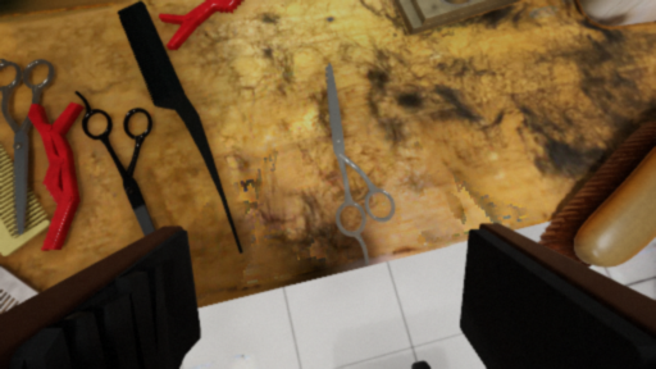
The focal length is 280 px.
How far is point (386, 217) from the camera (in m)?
0.211
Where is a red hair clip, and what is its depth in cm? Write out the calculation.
Location: (69, 196)
Endpoints: (56, 119), (56, 249)
Span in pixels = 249 - 119 = 130 px
True span ~ 10.0 cm
Depth = focal length * true span / span in pixels = 280 * 10.0 / 130 = 21.5 cm
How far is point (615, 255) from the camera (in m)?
0.174
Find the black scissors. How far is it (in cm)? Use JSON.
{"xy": [126, 176], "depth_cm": 21.6}
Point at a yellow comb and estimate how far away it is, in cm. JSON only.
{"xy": [7, 242], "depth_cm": 20.5}
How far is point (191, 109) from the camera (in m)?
0.229
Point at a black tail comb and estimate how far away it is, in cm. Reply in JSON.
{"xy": [167, 77], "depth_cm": 23.5}
